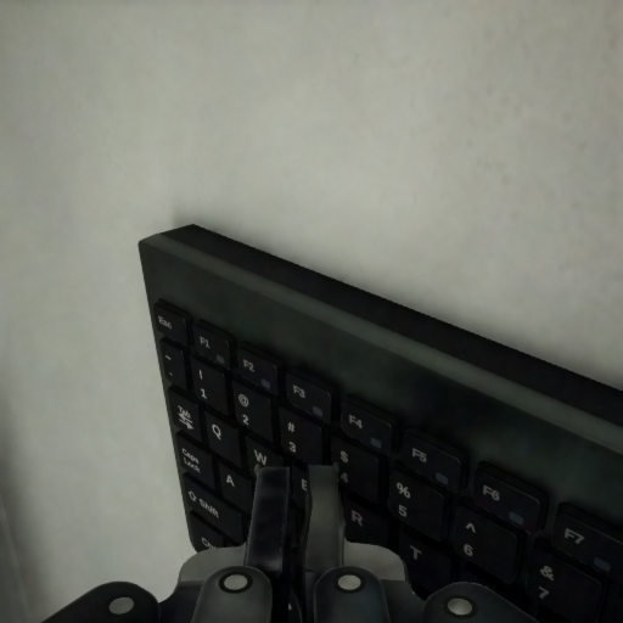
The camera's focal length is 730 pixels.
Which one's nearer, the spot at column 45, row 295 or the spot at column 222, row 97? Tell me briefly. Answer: Looks like the spot at column 222, row 97.
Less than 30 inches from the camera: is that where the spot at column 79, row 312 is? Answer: yes
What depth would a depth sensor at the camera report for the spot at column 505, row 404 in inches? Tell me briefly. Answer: Looks like 5.8 inches.
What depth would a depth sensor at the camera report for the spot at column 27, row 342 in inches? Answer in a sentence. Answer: The depth is 13.7 inches.
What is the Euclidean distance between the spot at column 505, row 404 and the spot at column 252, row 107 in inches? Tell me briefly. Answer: Just about 4.1 inches.
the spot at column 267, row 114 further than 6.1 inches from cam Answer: yes
